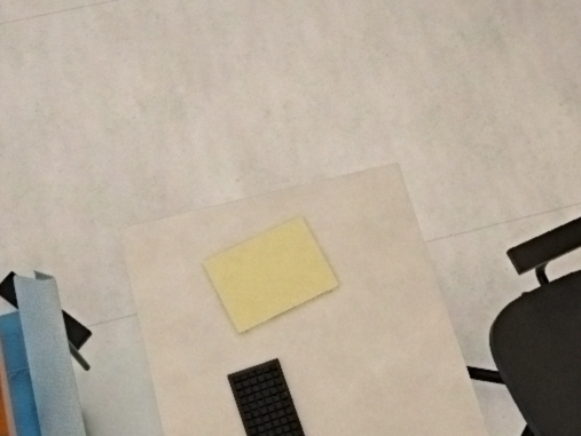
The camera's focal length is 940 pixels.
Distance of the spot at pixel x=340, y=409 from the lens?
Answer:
2.24 m
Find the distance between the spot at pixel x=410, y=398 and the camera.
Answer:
2.25 m
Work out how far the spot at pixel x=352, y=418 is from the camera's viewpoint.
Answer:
2.23 m
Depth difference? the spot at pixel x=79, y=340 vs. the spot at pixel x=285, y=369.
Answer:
0.72 m
